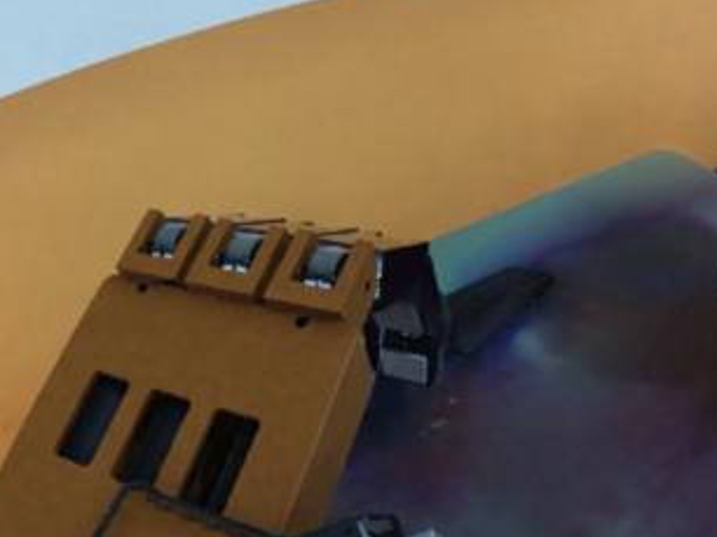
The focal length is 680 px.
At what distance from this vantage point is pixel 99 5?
45.4 cm

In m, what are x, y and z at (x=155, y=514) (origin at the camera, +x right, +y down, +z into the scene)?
(-0.067, 0.081, 0.207)

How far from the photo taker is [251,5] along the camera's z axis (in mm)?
514

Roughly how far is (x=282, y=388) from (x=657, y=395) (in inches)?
15.24

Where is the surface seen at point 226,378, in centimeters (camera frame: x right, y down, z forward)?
(-4.7, 3.9, 23.4)

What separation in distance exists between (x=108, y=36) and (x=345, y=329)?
14.01 inches

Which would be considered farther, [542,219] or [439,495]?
[542,219]

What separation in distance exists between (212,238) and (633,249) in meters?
0.52

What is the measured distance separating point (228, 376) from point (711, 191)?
0.69 meters

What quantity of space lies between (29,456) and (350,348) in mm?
128

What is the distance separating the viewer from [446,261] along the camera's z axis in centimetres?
67.7

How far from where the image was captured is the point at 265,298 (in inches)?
9.69

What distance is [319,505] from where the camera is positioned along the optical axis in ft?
0.74

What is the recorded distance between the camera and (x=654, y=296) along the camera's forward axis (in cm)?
59.7

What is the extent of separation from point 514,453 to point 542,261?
9.48 inches

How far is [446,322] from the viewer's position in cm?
57.8

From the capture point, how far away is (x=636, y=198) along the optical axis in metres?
0.73

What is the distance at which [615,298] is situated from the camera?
602 millimetres

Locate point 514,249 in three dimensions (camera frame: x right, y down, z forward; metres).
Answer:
(0.159, -0.019, 0.680)
